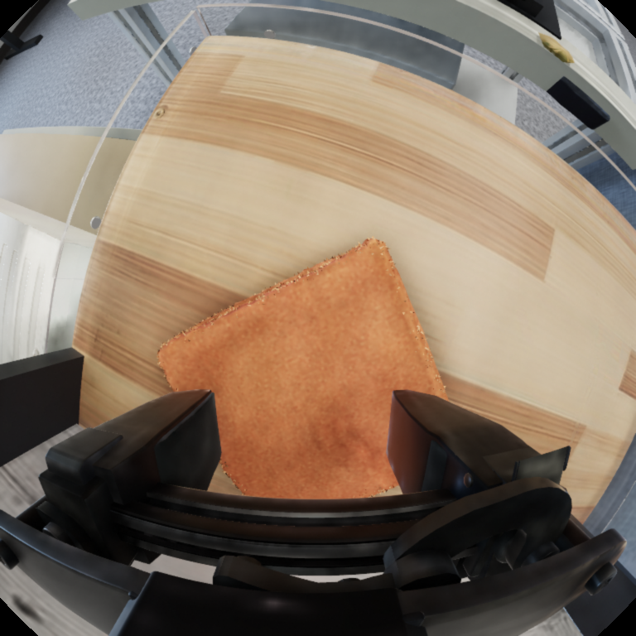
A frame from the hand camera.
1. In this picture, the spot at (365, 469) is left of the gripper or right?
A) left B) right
B)
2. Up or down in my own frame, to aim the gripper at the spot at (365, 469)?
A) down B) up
A)
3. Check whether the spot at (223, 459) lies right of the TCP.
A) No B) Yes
A)
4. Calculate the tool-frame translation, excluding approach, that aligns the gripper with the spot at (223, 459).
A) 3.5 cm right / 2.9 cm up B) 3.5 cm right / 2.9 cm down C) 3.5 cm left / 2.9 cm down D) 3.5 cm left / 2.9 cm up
C)
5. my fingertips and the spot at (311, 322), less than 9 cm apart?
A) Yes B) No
A)
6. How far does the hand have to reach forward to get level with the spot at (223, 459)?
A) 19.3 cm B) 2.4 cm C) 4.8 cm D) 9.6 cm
B)
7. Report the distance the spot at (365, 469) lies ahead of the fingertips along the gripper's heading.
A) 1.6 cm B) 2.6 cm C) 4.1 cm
B)
